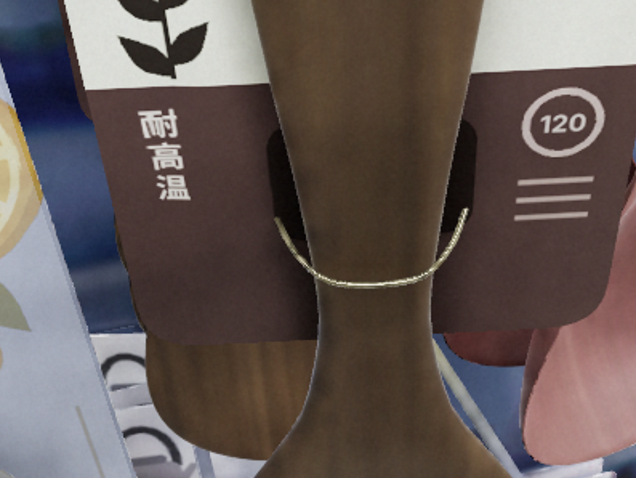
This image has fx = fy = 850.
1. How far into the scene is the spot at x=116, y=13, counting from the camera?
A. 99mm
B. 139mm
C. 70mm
A. 99mm
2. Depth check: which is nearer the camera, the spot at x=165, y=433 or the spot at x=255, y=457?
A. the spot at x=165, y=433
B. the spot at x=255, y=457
B. the spot at x=255, y=457
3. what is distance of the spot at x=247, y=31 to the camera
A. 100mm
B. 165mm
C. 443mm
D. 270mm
A. 100mm
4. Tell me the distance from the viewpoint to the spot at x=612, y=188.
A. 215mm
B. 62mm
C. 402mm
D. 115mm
D. 115mm
